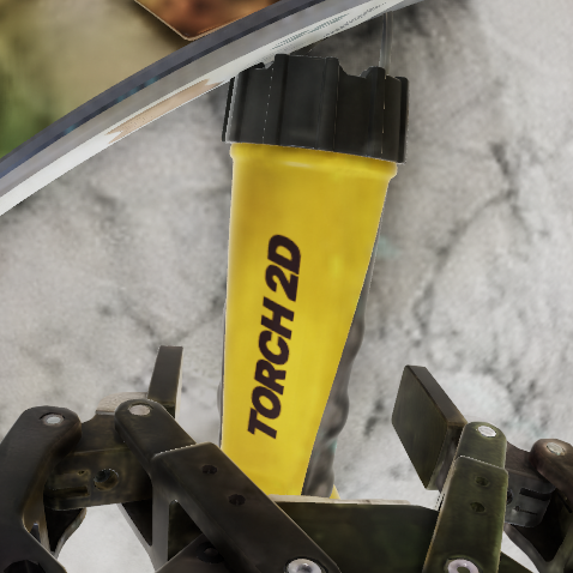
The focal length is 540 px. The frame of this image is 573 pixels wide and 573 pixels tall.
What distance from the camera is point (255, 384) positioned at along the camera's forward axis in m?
0.155

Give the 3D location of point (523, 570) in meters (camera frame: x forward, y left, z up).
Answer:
(0.082, -0.044, -0.048)

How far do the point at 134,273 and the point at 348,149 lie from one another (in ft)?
0.306

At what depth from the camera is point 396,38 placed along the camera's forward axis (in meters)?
0.177

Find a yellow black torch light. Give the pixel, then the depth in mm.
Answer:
[296, 131], 133 mm

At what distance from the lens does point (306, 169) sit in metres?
0.138

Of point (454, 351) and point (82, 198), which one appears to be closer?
point (82, 198)

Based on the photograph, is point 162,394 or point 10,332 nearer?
point 162,394

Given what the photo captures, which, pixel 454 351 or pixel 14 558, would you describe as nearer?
pixel 14 558

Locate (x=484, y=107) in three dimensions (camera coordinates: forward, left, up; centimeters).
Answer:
(18.7, -7.4, 6.8)

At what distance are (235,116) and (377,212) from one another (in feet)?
0.151

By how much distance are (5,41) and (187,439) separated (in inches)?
5.83

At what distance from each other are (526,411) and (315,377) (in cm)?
13.1

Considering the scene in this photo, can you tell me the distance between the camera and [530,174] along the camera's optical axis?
0.197 m

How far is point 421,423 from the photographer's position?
0.485ft

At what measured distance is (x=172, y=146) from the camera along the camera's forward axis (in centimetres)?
17.8

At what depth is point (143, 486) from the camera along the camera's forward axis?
0.111 metres

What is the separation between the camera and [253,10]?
15.8 centimetres
